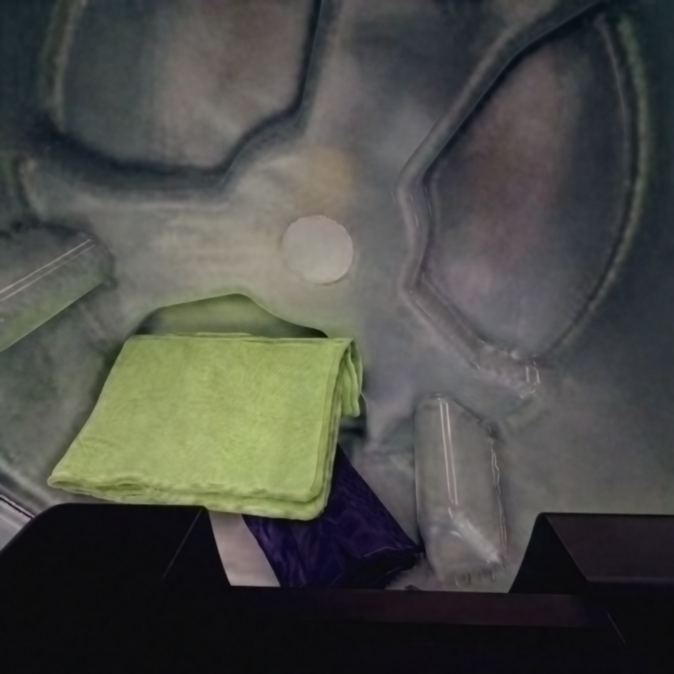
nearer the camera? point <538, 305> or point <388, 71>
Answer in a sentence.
Measured from the camera, the closer of point <538, 305> and point <388, 71> is point <388, 71>.
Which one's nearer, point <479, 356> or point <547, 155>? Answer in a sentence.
Point <479, 356> and point <547, 155> differ in depth, and the closer of them is point <547, 155>.
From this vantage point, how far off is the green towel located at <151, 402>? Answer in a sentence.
The distance between the lens and the green towel located at <151, 402> is 7.0 inches.
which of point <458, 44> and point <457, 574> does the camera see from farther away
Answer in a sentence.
Between point <458, 44> and point <457, 574>, the object deeper in the scene is point <457, 574>.
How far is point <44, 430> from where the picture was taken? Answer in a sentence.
The distance from the camera to point <44, 430> is 6.6 inches.
